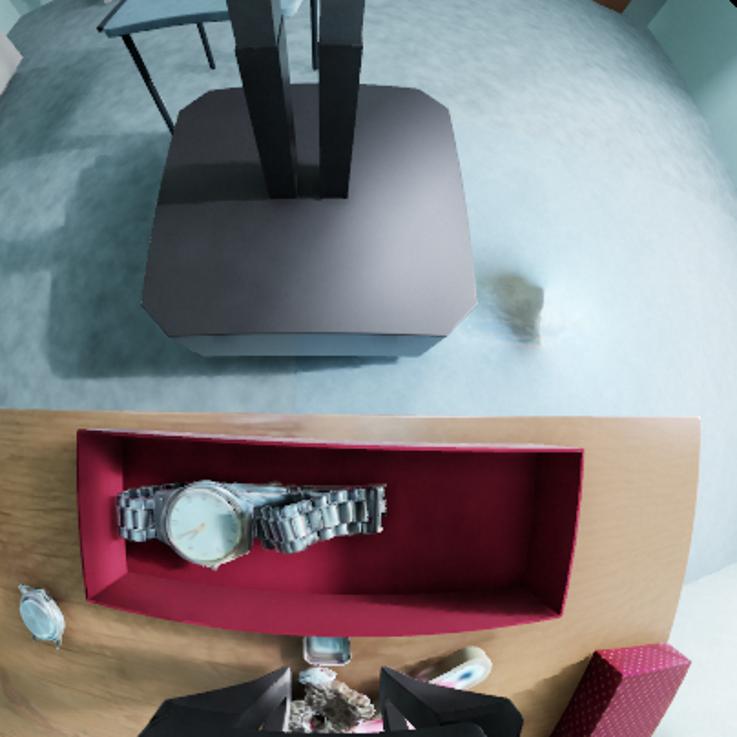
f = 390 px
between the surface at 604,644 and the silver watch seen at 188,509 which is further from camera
The surface at 604,644 is deeper.
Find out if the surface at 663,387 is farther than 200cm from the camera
Nope.
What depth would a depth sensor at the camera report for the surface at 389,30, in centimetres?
109.5cm.
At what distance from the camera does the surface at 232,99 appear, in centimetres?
Its depth is about 70.2cm.
